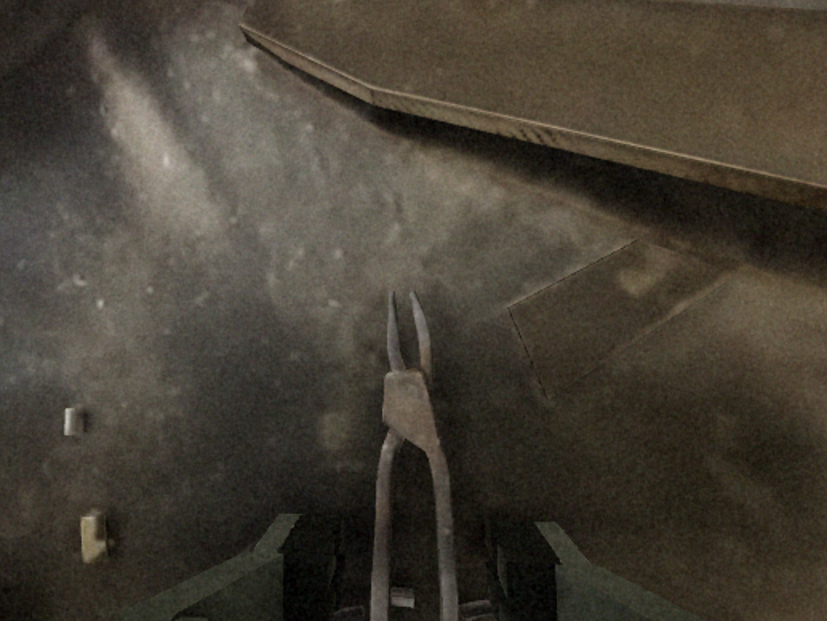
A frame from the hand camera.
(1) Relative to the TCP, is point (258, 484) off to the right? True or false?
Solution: false
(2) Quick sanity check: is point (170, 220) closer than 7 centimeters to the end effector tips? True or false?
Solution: false
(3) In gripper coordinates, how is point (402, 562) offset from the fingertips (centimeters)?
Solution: 0.3 to the left / 0.8 down / 0.7 forward
